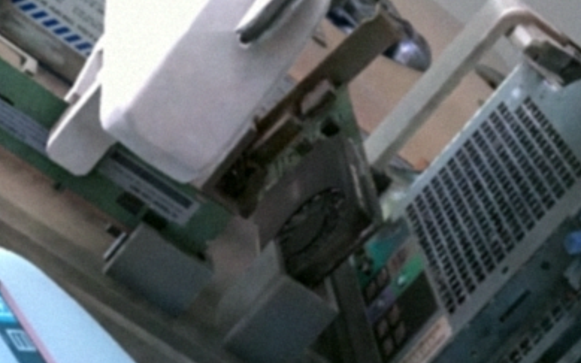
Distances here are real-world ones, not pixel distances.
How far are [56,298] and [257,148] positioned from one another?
0.287 m

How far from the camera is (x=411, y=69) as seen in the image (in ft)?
6.663

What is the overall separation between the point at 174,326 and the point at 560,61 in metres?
0.274

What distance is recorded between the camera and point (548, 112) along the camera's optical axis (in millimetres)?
617

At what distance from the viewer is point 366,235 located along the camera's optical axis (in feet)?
1.781

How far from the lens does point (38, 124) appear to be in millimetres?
490

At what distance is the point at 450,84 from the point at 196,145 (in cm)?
32.6

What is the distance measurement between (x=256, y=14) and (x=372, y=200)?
0.604 ft

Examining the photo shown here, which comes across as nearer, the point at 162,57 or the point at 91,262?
the point at 162,57

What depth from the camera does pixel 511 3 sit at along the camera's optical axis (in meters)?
0.693

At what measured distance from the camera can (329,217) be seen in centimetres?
55.2

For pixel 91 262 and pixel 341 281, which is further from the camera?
pixel 341 281

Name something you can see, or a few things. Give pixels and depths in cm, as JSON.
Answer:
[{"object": "green ram", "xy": [185, 217], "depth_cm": 51.2}]

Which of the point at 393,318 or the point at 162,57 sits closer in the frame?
the point at 162,57

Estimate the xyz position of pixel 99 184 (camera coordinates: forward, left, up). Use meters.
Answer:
(0.504, 0.072, -0.001)

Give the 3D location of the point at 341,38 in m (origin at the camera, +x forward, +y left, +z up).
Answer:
(1.829, -0.069, 0.195)

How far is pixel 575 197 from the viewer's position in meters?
0.554

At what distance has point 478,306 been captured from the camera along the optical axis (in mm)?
567
